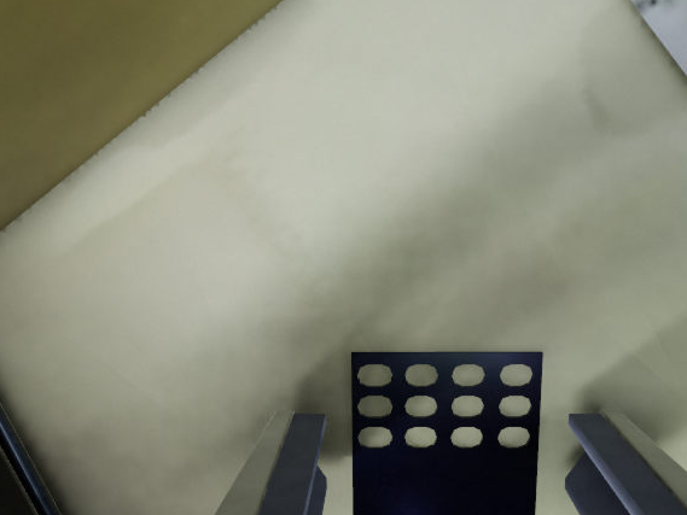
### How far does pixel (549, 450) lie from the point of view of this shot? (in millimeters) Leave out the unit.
144

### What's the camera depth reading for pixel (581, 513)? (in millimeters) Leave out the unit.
126

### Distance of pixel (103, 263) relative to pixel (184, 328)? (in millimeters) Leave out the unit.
25

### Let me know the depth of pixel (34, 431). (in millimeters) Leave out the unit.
152

